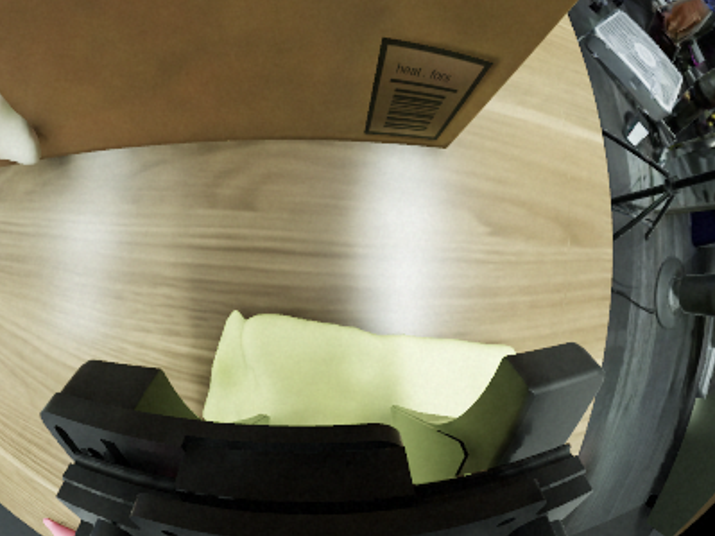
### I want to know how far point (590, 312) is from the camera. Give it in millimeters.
~175 mm

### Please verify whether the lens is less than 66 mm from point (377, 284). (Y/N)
N

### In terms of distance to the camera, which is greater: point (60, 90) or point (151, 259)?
Point (151, 259)

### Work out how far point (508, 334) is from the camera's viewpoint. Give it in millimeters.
~169 mm

